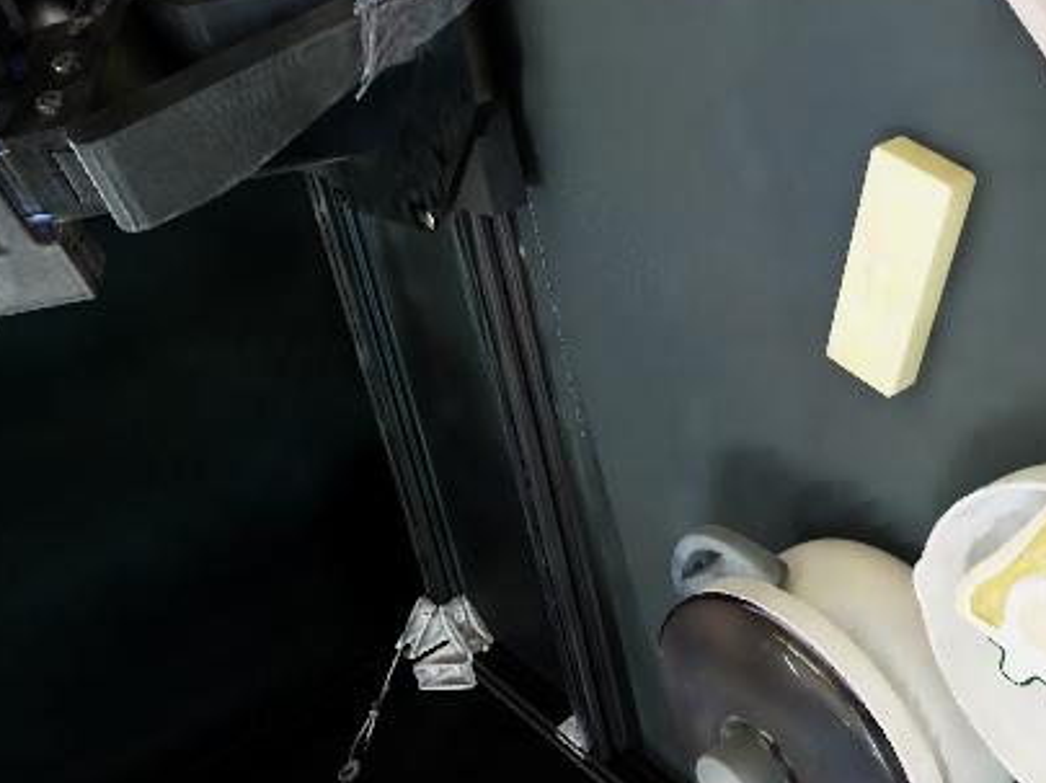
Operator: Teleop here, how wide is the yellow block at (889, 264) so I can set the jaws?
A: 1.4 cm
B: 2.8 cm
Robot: B
